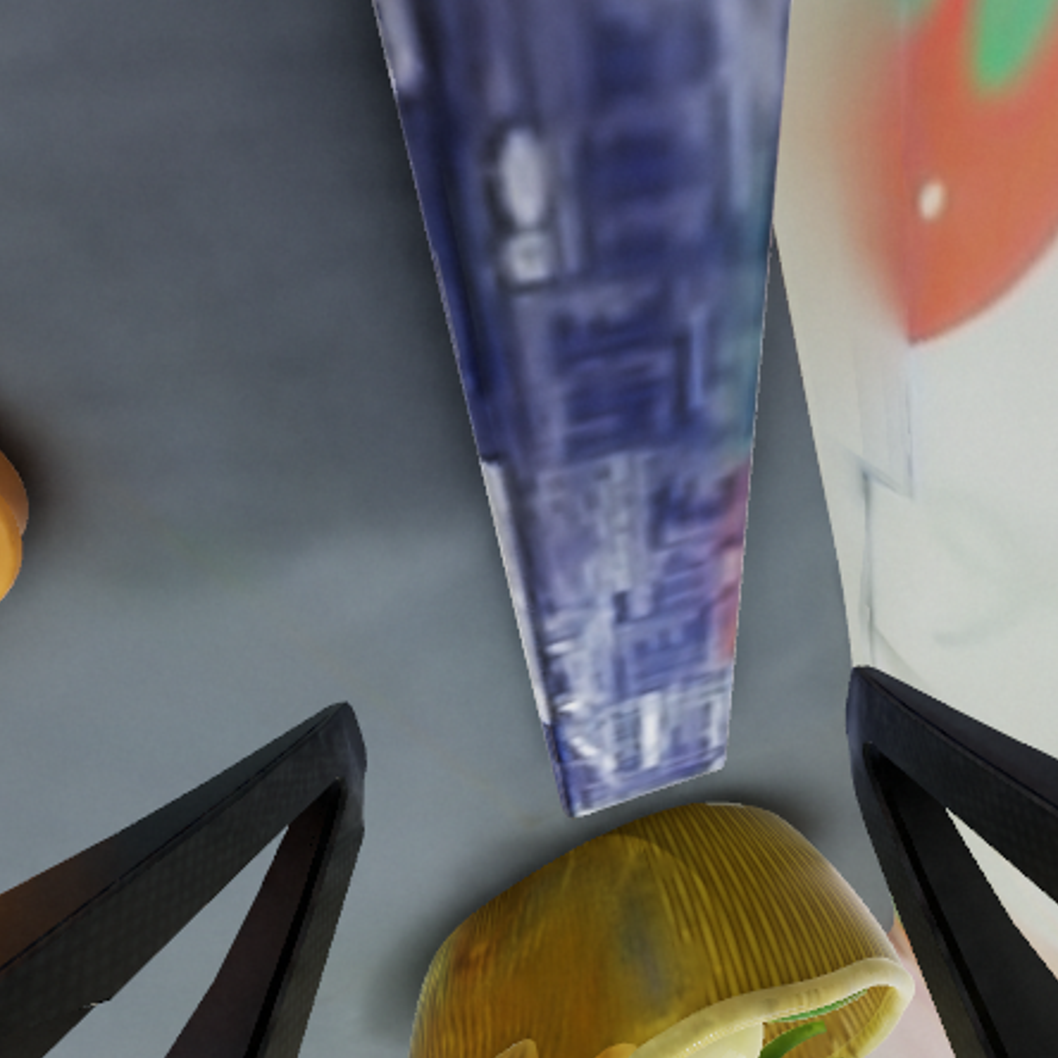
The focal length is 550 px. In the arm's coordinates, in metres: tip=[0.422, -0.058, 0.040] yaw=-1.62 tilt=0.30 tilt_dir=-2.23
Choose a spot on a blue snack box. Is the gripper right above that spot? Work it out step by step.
Blue snack box: pixel (523, 58)
Where the gripper would land: (541, 542)
Error right in the image ≈ 0.008 m (measured parallel to the ground, though from here the point appears left of the landing spot)
Error up in the image ≈ 0.097 m
Image right, in the arm's axes = (cos(yaw), sin(yaw)) = (cos(-1.62), sin(-1.62)) = (-0.049, -0.999)
Image up, in the arm's axes = (-sin(yaw), cos(yaw)) = (0.999, -0.049)
Move = error right × image right + error up × image up = 0.008 × (-0.049, -0.999) + 0.097 × (0.999, -0.049) = (0.097, -0.013) m
Target = tip + move = (0.422, -0.058) + (0.097, -0.013) = (0.519, -0.071) m
Distance to move = √(0.097² + (-0.013)²) = 0.098 m
Lined up (within 0.02 m)? 0.098 ≥ 0.02, so no
